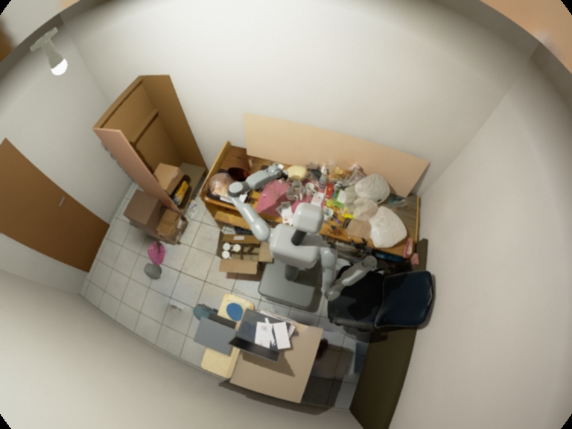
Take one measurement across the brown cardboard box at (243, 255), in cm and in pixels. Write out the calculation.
True span ~ 41.5 cm
Edges: (241, 273), (247, 235)
Span in pixels = sqrt((247 - 241)**2 + (273 - 235)**2) = 38 px
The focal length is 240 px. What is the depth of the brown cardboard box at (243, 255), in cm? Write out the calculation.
Depth = focal length * true span / span in pixels = 240 * 41.5 / 38 = 262.1 cm
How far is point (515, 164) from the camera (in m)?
0.897
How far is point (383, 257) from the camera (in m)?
2.202
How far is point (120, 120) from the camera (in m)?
1.768
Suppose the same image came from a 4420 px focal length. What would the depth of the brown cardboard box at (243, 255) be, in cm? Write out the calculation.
Depth = focal length * true span / span in pixels = 4420 * 41.5 / 38 = 4827.1 cm
